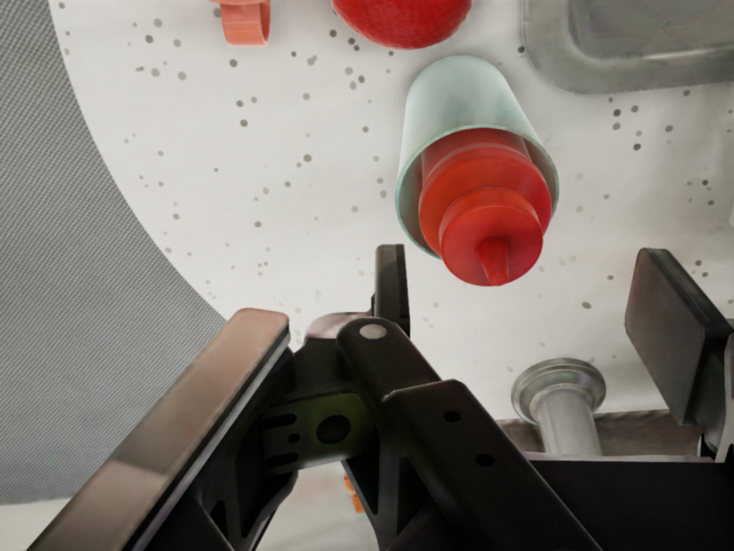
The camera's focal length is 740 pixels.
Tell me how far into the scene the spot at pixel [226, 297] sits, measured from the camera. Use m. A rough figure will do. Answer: It's about 0.33m away.
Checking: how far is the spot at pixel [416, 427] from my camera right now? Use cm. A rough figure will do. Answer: The depth is 10cm.
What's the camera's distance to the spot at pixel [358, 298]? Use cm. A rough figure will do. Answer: Depth: 33cm.
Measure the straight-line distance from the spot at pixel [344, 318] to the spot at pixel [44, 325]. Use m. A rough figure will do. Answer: Around 0.38m, point to point.
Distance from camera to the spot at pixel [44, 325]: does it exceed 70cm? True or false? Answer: False
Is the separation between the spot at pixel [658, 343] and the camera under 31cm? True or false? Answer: True
